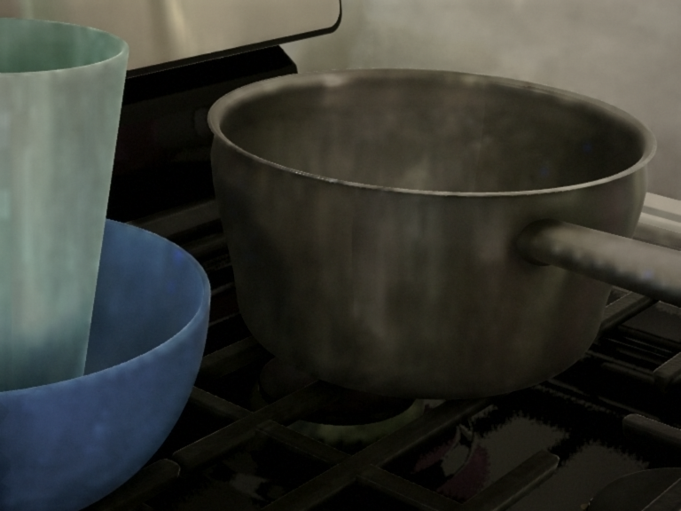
Does the metal saucepan at (512, 211) fall at a range of less than 8 inches from the camera? Write 1 for yes and 0 for no.
=> 0
How far away from the viewer does the spot at pixel (633, 364) sit? Give it in inches.
=> 28.3 inches
Relative to the camera, is the spot at pixel (207, 494) farther off than the spot at pixel (483, 501)? Write 1 for yes and 0 for no.
=> 1
Estimate the camera's range to the spot at pixel (424, 397). Give it in inches.
=> 21.9 inches
depth from camera for the spot at pixel (296, 394)
Give it in inches.
=> 22.3 inches
Find the depth of the spot at pixel (655, 68). Give it in inches.
=> 32.2 inches
What's the distance from my viewpoint to the spot at pixel (16, 467)? Give it in inches.
=> 16.5 inches
How far is the metal saucepan at (512, 211) to the spot at pixel (207, 494)? Give it in inches.
=> 7.8 inches
